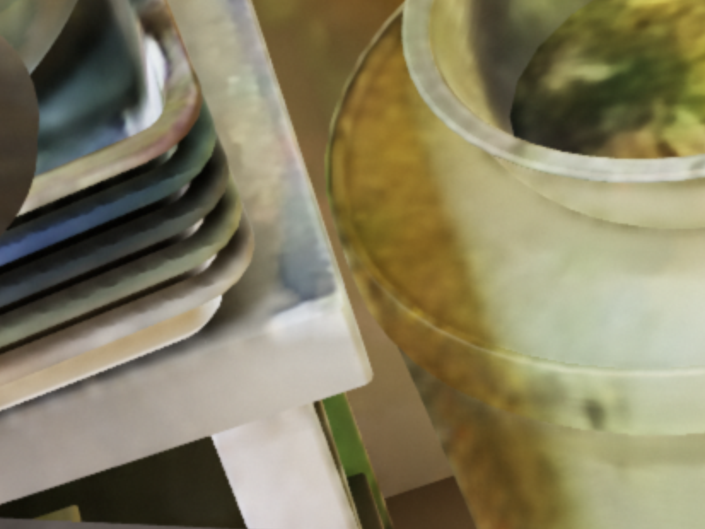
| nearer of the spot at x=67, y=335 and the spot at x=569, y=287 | The spot at x=67, y=335 |
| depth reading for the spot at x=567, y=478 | 6.4 ft |
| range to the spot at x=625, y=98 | 6.4 ft |
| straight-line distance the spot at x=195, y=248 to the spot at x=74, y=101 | 0.3 ft |
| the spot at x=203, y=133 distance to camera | 4.6 ft |
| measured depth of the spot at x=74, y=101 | 4.8 ft |
